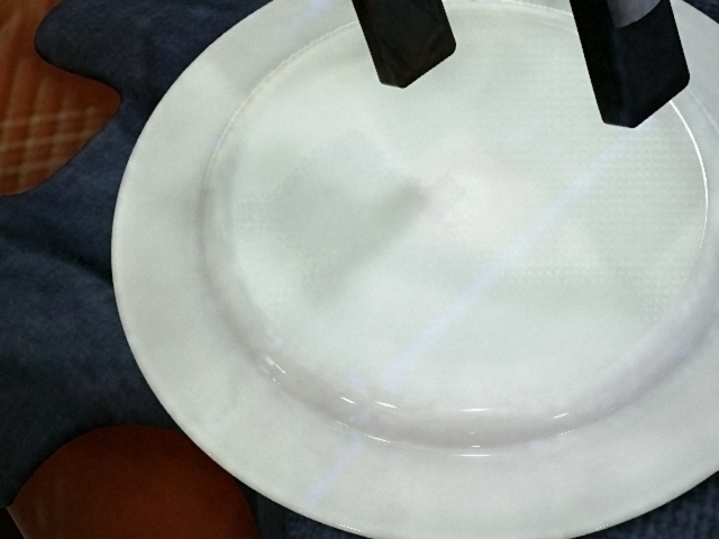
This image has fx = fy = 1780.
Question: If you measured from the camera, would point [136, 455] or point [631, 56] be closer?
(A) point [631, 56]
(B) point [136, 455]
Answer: (A) point [631, 56]

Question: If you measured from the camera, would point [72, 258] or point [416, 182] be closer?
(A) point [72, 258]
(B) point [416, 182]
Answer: (B) point [416, 182]

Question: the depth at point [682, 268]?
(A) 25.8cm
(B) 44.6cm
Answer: (B) 44.6cm

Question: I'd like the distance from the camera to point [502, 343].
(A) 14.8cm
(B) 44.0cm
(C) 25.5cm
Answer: (B) 44.0cm

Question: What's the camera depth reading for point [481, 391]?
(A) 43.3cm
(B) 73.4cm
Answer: (A) 43.3cm

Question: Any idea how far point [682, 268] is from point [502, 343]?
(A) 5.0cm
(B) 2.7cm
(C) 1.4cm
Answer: (A) 5.0cm

